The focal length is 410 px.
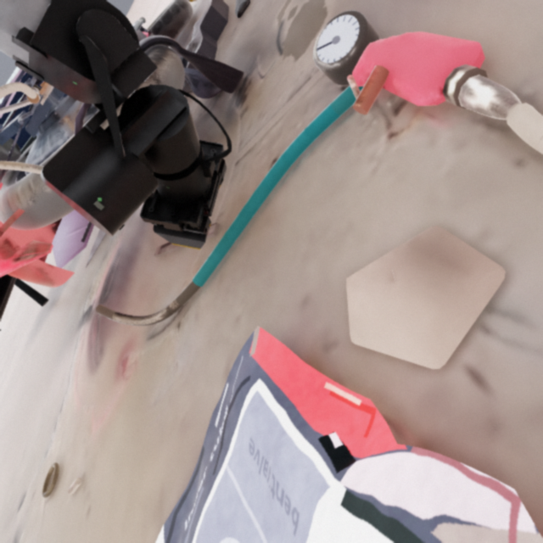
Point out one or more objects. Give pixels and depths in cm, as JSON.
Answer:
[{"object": "teal hose", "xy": [216, 257], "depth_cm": 49.9}, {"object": "pink tyre inflator", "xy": [416, 69], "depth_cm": 30.7}, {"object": "card", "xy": [433, 272], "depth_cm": 25.4}]

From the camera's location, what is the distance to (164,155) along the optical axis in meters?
0.346

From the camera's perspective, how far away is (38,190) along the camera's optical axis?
0.522 m

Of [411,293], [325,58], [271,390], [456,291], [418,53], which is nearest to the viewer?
[456,291]

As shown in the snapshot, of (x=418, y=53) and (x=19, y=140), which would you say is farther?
(x=19, y=140)

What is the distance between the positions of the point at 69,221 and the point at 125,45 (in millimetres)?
1123

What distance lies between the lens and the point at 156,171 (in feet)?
1.219

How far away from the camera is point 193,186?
403 millimetres

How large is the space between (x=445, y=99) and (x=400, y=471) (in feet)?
0.802

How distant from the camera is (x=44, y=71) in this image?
1.037 feet

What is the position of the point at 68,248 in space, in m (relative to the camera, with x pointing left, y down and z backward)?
(0.601, -0.069, -1.223)

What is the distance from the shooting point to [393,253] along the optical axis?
288 mm

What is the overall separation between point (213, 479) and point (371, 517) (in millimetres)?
158

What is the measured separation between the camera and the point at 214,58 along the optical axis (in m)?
0.937

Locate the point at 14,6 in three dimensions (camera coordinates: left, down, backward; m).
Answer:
(0.168, -0.174, -0.271)

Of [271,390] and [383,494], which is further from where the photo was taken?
[271,390]

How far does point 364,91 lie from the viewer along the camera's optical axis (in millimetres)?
336

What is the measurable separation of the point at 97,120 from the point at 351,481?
0.968 ft
